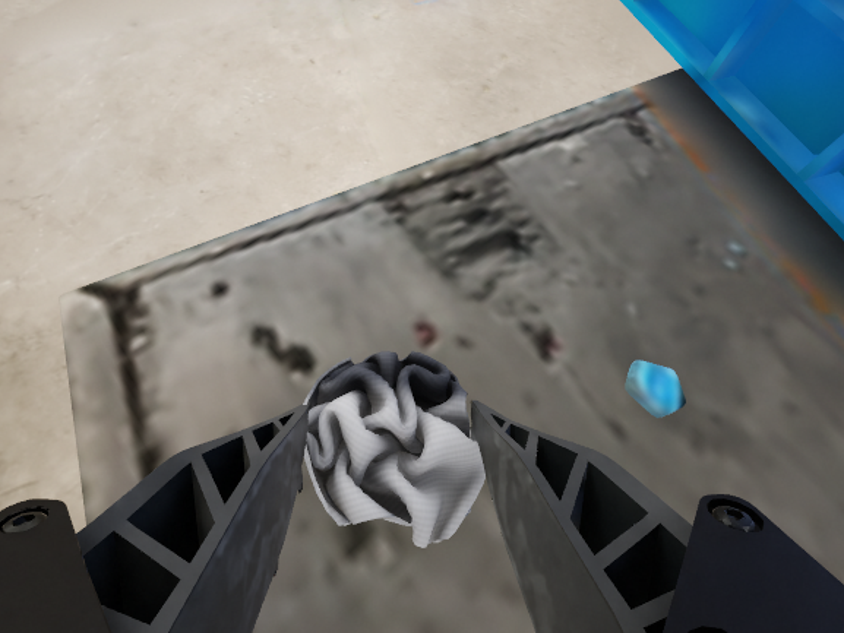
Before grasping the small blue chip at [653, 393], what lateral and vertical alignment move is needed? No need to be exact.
right by 0.08 m and up by 0.00 m
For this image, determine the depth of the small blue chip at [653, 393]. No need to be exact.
0.14 m
